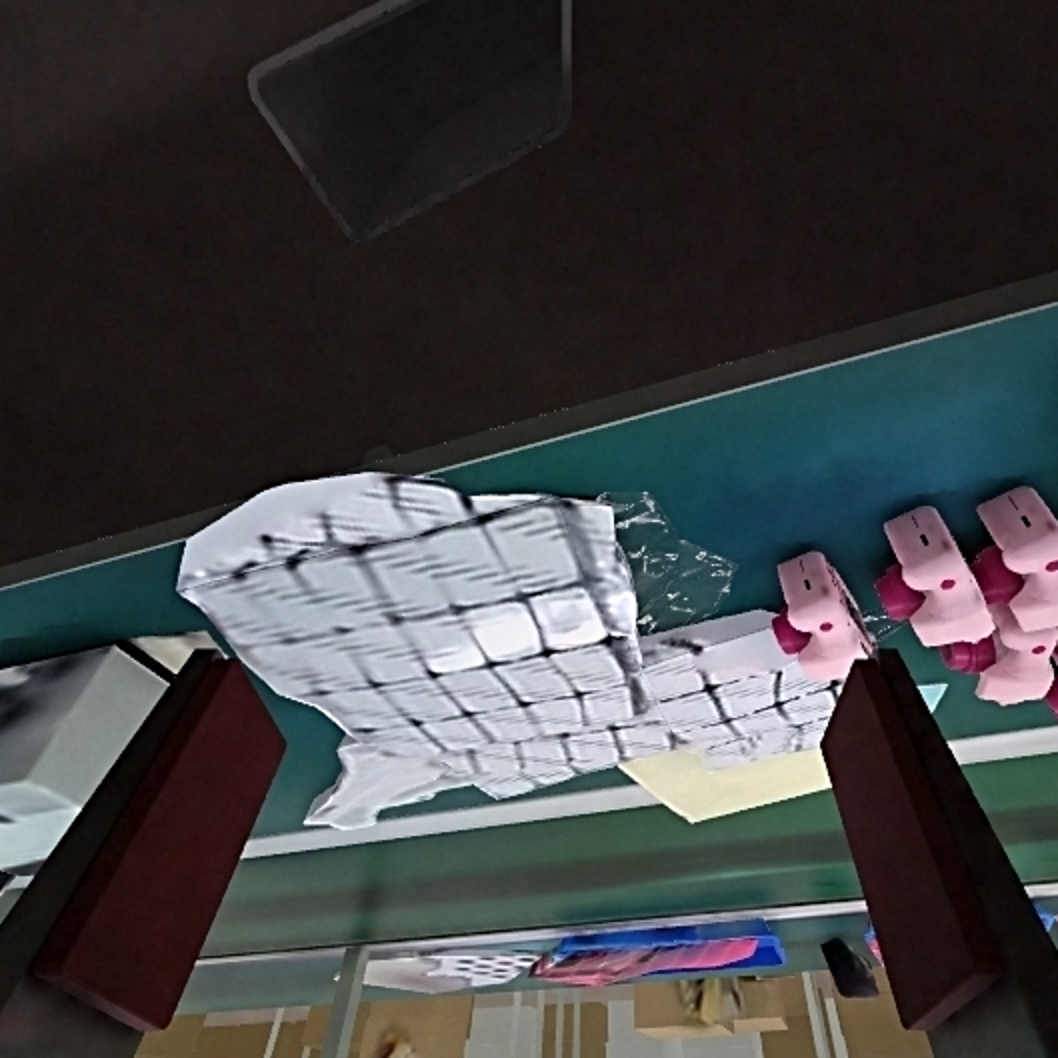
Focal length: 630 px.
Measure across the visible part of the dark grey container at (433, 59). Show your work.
Physical size: about 27.6 cm
Edges: (294, 161), (571, 19)
Size in the image = sqrt((571 - 294)^2 + (161 - 19)^2) = 311 px
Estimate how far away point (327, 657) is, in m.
0.424
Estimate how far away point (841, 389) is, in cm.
30.7
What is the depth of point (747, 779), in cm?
61.2
